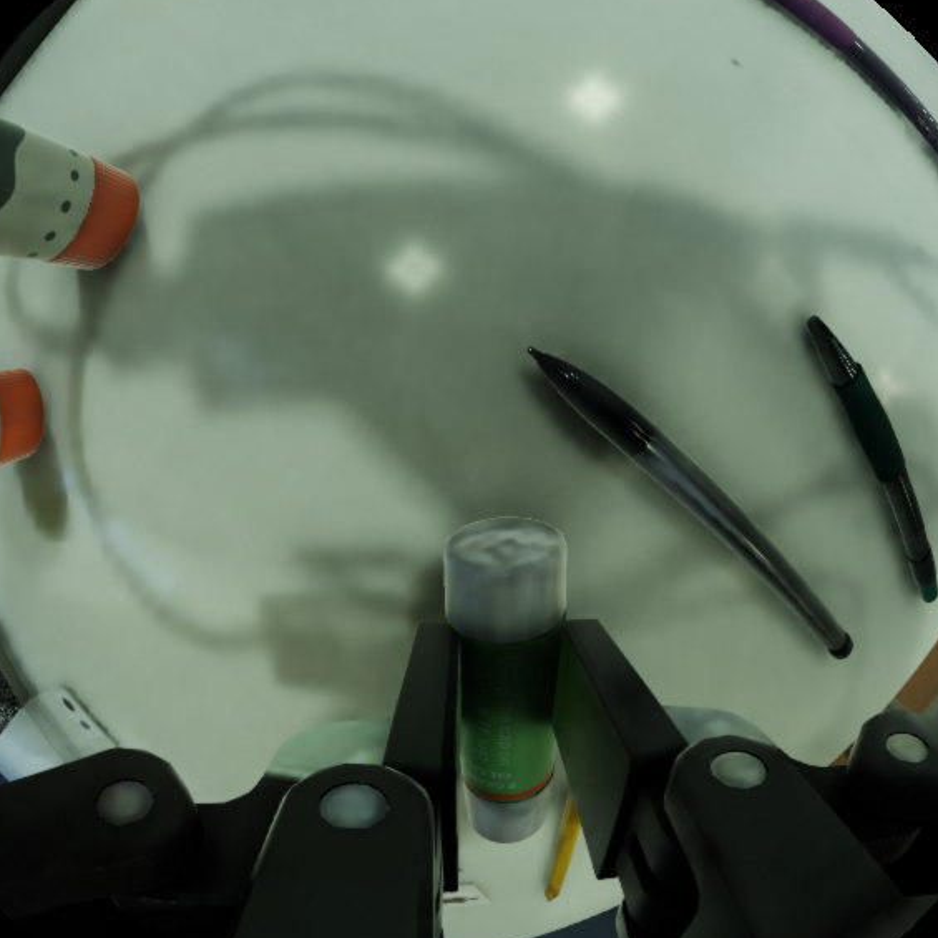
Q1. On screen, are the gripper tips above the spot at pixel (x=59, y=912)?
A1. Yes.

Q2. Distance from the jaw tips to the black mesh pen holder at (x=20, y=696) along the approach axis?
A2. 0.027 meters along the approach axis.

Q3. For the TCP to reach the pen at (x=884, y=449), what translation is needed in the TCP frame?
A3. 0.105 meters to the right, 0.042 meters up and 0.011 meters forward to get there.

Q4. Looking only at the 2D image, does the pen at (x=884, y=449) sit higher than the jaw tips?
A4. Yes.

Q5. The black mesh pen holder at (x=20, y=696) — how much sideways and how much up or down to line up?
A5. 0.204 meters to the left and 0.063 meters down should do it.

